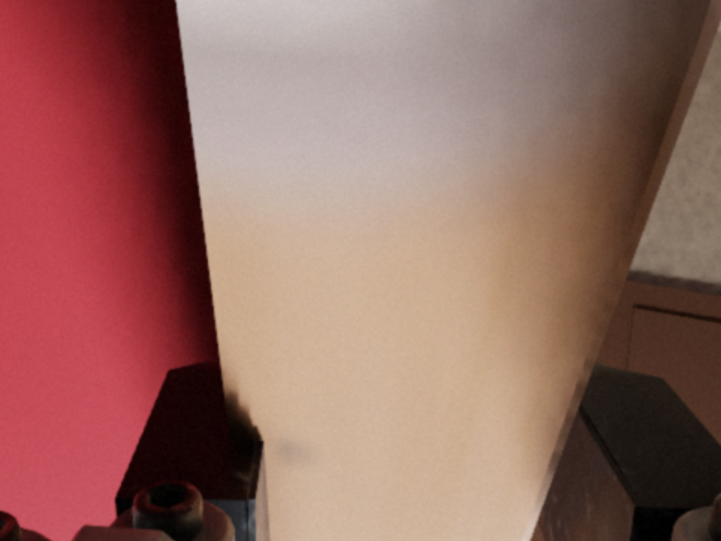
Q1. What depth does the camera see the point at 156,94 at? Use a full sentence.
A1. By my estimate, the point at 156,94 is 11.7 cm from the camera.

Q2. Depth estimate for the point at 3,490, please. Use a full sentence.
A2. Seen from the camera, the point at 3,490 lies at a depth of 18.7 cm.

Q3. How much distance separates the camera from the point at 166,389? Use a full sentence.
A3. The distance between the camera and the point at 166,389 comes out to 9.1 cm.

Q4. Please report the distance between the lens and the point at 549,290. Use a full sentence.
A4. In camera coordinates, the point at 549,290 has a depth of 6.6 cm.

